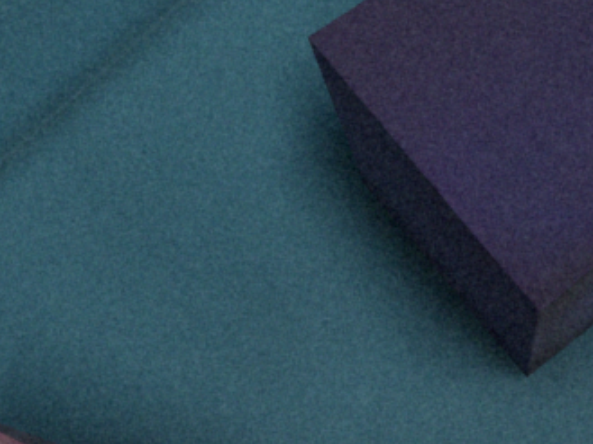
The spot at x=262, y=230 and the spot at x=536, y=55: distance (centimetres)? ~8.6 cm
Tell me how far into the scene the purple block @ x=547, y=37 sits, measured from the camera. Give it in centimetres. ~14.2 cm
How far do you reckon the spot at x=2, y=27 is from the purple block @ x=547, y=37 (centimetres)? ~12.6 cm
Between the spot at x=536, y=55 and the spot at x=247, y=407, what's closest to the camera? the spot at x=536, y=55
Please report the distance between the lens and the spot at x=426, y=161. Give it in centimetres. ~13.8 cm
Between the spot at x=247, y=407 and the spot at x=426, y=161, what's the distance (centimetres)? ~7.8 cm
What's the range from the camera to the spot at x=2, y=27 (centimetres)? ~20.8 cm
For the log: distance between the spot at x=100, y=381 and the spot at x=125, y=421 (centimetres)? ~1.1 cm
